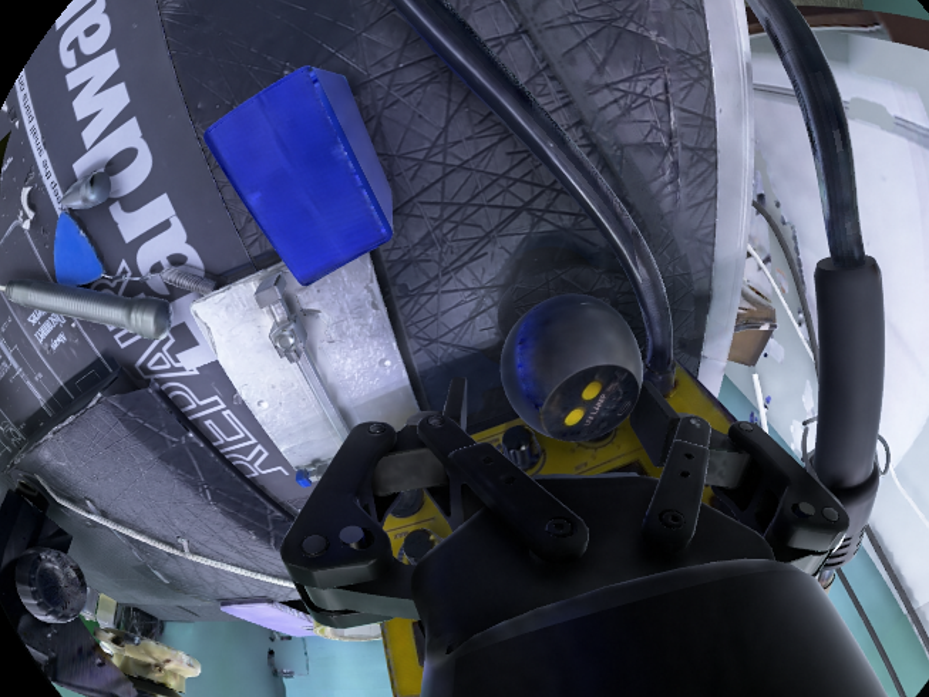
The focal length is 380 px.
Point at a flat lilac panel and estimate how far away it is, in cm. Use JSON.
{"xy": [265, 609], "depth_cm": 25.4}
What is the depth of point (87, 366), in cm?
12.1
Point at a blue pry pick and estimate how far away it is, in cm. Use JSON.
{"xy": [84, 266], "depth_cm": 9.4}
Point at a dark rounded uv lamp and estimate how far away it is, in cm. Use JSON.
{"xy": [576, 347], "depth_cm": 13.7}
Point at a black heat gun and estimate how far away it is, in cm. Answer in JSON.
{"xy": [845, 357], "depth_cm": 8.9}
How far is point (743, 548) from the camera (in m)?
0.066
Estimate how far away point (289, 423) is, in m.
0.167
